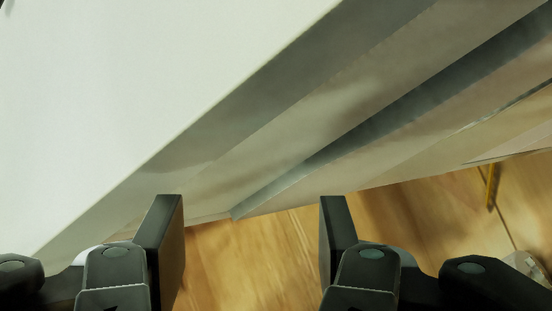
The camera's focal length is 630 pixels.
**Question:** depth of pixel (315, 223)
(Unit: inches) Tell me briefly.
**Answer:** About 44.5 in from the camera.

**Question:** How far is pixel (315, 223) to the pencil seen at (487, 199)? (Unit: inches) Tell me briefly.
**Answer:** Somewhere around 13.3 in.

**Question:** Pixel (448, 109) is how far from pixel (154, 225)? (Unit: inches) Tell me briefly.
**Answer:** Around 8.6 in.

**Question:** how far between pixel (186, 200) and pixel (226, 21)
(Unit: inches) Tell me briefly.
**Answer:** Approximately 7.4 in.

**Question:** Work out which of pixel (288, 78) and the pencil seen at (487, 199) is closer to the camera. Answer in a sentence.
**Answer:** Pixel (288, 78) is closer.

**Question:** How far from the camera would you say pixel (295, 298) is? (Unit: inches) Tell me briefly.
**Answer:** Close to 46.4 in.

**Question:** What's the 3D distance pixel (288, 78) to pixel (295, 298)? (Unit: inches) Tell me briefly.
**Answer:** 41.6 in

